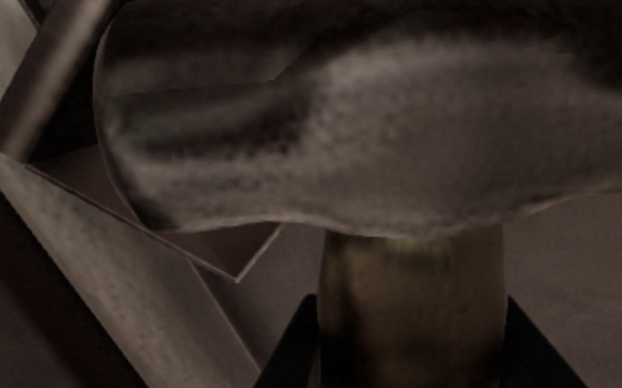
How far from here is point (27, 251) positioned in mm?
225

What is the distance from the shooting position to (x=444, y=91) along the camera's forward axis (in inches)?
3.18

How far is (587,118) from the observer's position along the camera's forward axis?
8.2cm

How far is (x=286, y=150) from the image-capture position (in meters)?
0.087

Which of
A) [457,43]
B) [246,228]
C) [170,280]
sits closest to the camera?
[457,43]

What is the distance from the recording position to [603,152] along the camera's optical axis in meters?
0.084

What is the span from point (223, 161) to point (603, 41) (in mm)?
46

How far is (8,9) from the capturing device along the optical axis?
17.8 centimetres

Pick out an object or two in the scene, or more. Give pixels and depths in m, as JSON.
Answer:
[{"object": "hammer", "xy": [319, 105], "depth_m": 0.083}]

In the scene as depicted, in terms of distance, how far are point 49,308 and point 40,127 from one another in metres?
0.096

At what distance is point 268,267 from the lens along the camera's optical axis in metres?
0.222

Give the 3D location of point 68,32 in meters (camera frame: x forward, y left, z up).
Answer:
(0.146, 0.048, 0.032)

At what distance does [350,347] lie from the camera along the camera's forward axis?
10.7 centimetres

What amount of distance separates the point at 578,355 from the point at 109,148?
0.192 m

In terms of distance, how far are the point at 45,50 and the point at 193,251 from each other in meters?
0.056

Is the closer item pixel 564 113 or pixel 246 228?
pixel 564 113

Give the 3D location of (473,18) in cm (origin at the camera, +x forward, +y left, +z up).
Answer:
(7.7, -1.8, 1.9)

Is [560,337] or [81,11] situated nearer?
[81,11]
